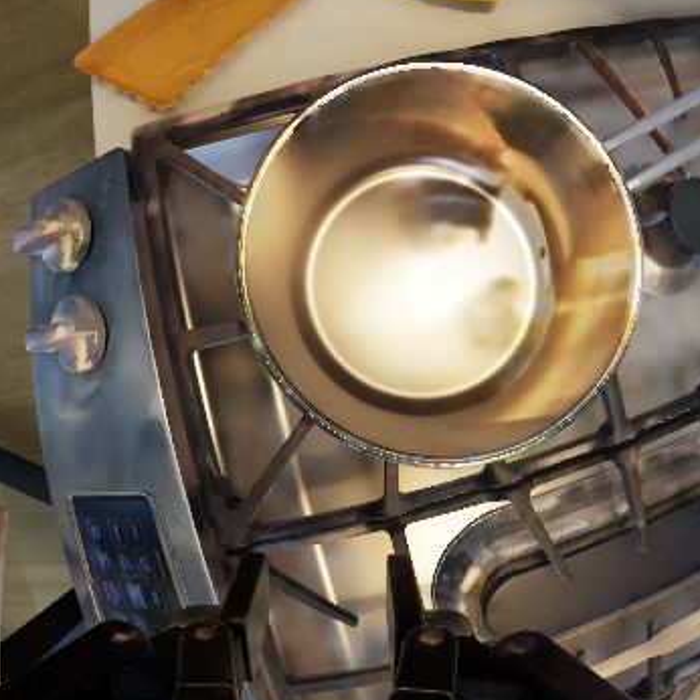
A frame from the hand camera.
Between the orange rectangular tray located at 177,39 and the stainless steel saucepan located at 423,288, what's the distance, in millimeters? Format: JSON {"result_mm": 272}
Now determine: the stainless steel saucepan located at 423,288 or the spot at 203,296, which is farther from the camera? Format: JSON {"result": "spot at 203,296"}
Tell me the distance from the camera to the spot at 183,49. Give it in millimeters. Format: JSON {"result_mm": 360}
Give the depth of the range knob located at 75,229 relative to the camera. Give it in millimeters. Format: JSON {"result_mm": 324}
Work out whether the spot at 302,336 or the spot at 593,555 is the more distant one. Format: JSON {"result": "spot at 593,555"}
Camera-to-orange rectangular tray located at 177,39 range, in millimeters? Format: JSON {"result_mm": 360}
For this image, determine the depth of the spot at 539,31. Give it in millimeters. Format: JSON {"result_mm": 357}
